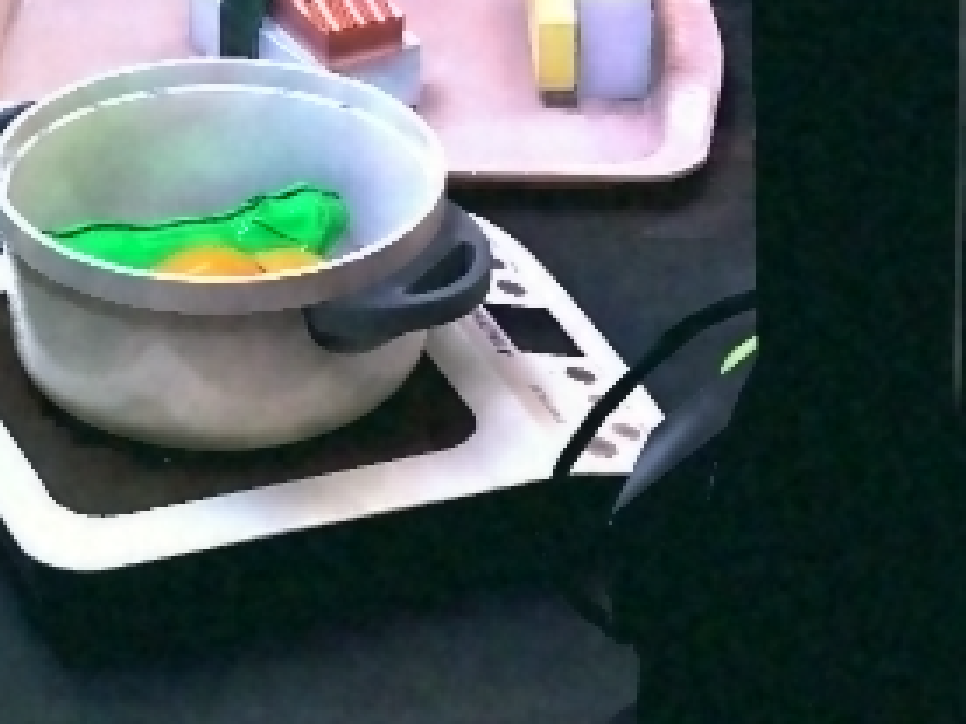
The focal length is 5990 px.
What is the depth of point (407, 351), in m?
1.526
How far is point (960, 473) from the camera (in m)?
1.171
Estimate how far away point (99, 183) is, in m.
1.573
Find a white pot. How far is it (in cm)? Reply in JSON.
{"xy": [131, 155], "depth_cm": 157.5}
